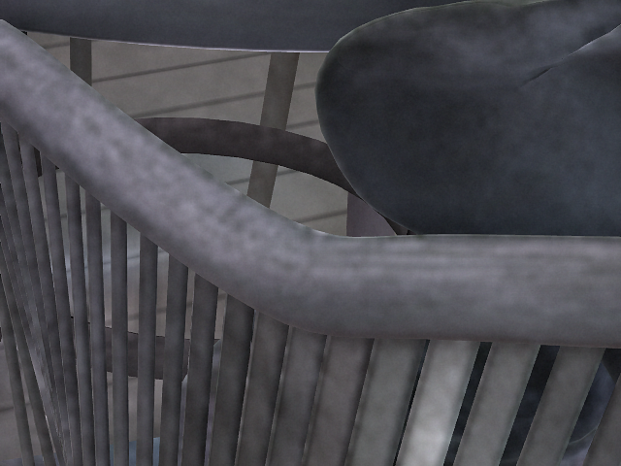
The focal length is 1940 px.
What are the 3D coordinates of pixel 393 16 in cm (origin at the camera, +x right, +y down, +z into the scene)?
(2.8, -7.2, 64.8)

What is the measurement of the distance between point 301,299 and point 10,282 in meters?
0.337

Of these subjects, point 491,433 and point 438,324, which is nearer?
point 438,324

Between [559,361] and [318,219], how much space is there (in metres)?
1.579

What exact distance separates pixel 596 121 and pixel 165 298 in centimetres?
144.7

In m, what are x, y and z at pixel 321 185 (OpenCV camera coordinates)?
(0.013, -0.055, 2.280)

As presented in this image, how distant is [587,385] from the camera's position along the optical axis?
25.03 inches

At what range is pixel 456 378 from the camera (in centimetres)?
65.5

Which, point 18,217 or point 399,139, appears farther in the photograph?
point 18,217

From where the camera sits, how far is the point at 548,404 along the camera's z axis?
2.114ft

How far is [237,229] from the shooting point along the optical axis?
68.9cm

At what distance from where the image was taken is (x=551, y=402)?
0.643 metres

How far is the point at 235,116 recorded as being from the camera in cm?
242.8

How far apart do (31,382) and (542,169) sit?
17.55 inches

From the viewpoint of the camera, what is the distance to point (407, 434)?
0.684 m

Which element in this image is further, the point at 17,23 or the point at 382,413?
the point at 17,23

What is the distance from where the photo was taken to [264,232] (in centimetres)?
68.1

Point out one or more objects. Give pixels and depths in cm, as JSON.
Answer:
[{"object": "chair", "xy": [343, 375], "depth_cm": 68.3}]
